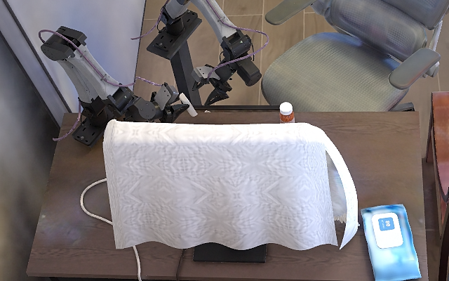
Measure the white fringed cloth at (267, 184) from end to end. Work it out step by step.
Physical size ≈ 68.6 cm
Opposite edges: (107, 183), (354, 186)
Apparent size = √((354 - 107)² + (186 - 183)²) = 247 px
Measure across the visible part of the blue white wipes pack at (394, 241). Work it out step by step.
Physical size ≈ 13.1 cm
Opposite edges: (368, 248), (412, 238)
Apparent size = √((412 - 368)² + (248 - 238)²) = 45 px
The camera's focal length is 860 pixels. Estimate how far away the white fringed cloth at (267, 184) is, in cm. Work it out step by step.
Depth = focal length · physical size / apparent size = 860 · 68.6 / 247 = 238.9 cm
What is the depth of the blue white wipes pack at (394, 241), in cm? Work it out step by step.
Depth = focal length · physical size / apparent size = 860 · 13.1 / 45 = 250.4 cm
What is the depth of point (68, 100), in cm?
315.7
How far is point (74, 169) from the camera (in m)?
2.840
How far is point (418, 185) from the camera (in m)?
2.643
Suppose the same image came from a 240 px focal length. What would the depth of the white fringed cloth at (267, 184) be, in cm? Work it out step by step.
Depth = focal length · physical size / apparent size = 240 · 68.6 / 247 = 66.7 cm
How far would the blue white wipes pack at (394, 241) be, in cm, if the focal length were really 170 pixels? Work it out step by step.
Depth = focal length · physical size / apparent size = 170 · 13.1 / 45 = 49.5 cm
